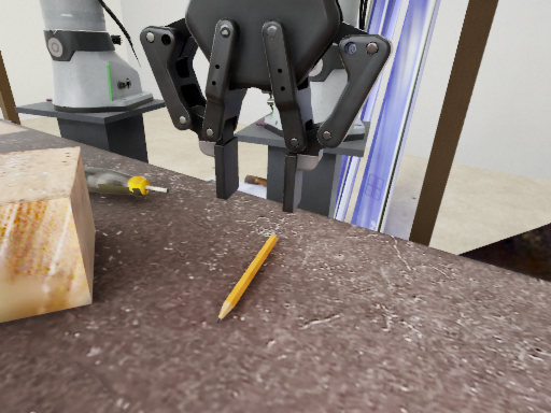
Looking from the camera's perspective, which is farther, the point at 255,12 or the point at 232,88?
the point at 232,88

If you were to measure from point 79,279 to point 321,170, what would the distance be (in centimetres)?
49.6

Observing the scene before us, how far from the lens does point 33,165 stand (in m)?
0.225

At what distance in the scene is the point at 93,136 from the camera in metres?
0.769

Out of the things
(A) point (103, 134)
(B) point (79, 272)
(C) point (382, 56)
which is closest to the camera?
(C) point (382, 56)

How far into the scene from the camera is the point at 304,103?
190mm

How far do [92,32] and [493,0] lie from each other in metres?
0.985

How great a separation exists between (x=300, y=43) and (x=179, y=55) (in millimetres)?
75

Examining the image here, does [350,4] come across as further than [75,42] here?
No

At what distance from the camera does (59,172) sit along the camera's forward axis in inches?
8.41

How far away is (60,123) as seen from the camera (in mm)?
780

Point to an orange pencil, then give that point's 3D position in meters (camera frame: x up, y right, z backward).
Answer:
[235, 296], at (-0.058, -0.026, -0.223)

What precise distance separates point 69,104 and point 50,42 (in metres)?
0.116

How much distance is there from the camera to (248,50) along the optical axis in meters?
0.181

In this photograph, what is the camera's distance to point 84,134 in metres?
0.774

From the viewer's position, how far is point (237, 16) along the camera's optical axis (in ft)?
0.576

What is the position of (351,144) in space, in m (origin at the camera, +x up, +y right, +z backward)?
(0.105, 0.128, -0.584)

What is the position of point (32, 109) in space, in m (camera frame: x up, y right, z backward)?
(0.203, -0.505, -0.719)
